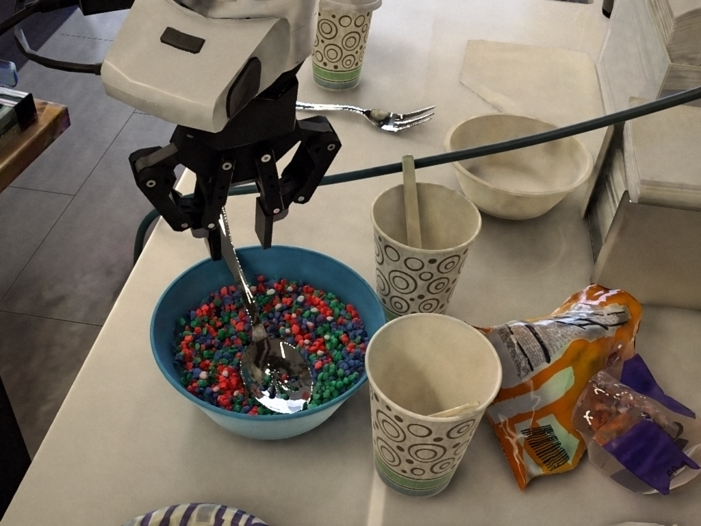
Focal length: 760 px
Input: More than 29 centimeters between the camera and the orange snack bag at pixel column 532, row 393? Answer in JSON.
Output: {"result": true}
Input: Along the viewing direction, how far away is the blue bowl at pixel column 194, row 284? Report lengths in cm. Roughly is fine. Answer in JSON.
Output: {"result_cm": 61}
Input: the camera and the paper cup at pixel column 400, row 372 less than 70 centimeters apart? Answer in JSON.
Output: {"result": true}
